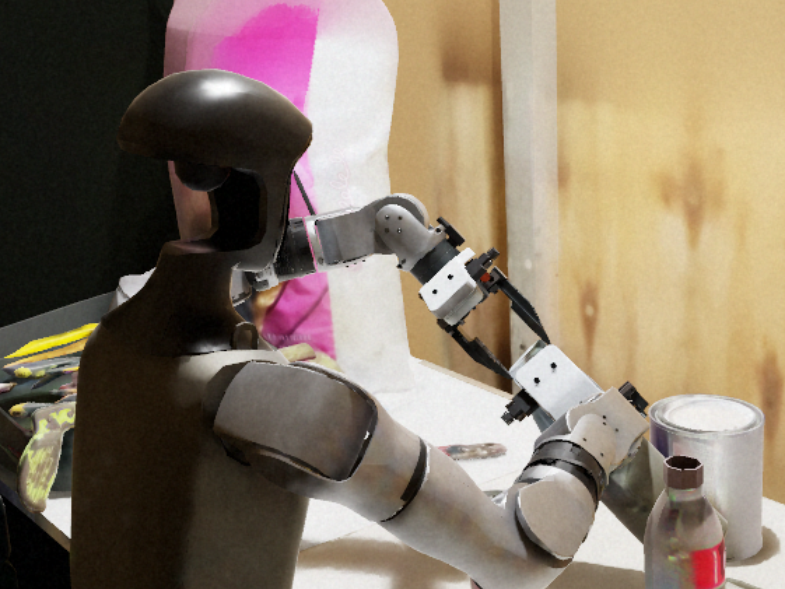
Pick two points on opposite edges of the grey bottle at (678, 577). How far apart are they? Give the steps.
Actual size ≈ 6.2 cm
Endpoints: (644, 577), (724, 577)
Size in the image = 724 - 644 = 80 px
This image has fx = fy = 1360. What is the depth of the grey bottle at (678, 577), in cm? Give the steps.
Distance from the camera = focal length * actual size / size in the image = 1360 * 6.2 / 80 = 105.4 cm
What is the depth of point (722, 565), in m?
1.095
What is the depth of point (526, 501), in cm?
95.6
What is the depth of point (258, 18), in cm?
169.9
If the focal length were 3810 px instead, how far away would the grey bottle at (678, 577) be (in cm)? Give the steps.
Distance from the camera = focal length * actual size / size in the image = 3810 * 6.2 / 80 = 295.3 cm
